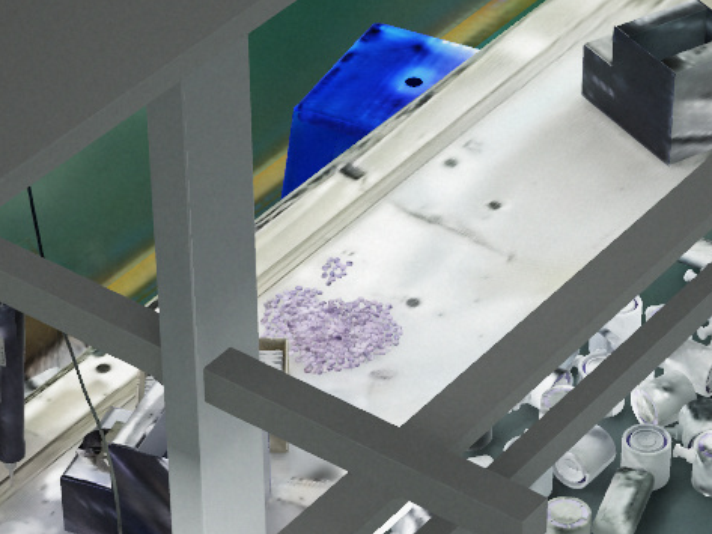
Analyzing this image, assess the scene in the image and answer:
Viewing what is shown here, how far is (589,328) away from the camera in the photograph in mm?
2156

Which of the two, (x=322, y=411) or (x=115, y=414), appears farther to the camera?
(x=115, y=414)

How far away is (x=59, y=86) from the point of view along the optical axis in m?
1.812

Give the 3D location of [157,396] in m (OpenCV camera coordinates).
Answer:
(-0.206, 0.135, 3.202)

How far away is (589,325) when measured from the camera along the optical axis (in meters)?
2.154

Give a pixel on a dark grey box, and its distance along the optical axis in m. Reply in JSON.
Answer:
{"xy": [700, 71], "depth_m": 3.702}

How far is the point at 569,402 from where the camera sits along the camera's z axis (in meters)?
2.084

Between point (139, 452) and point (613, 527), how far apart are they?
50.2cm

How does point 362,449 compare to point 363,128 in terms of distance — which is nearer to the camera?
point 362,449

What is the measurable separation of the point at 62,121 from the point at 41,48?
79 mm

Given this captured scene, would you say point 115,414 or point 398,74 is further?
point 398,74

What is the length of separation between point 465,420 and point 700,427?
128.5 centimetres

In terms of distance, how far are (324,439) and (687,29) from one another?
186.7 centimetres

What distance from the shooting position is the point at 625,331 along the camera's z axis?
137.29 inches

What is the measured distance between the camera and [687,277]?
11.711ft

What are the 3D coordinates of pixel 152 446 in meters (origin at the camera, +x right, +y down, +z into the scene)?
(-0.209, 0.184, 3.173)

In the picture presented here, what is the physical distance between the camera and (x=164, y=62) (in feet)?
6.008

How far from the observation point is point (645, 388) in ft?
11.051

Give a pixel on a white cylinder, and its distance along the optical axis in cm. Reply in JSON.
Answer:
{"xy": [643, 468], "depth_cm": 329.1}
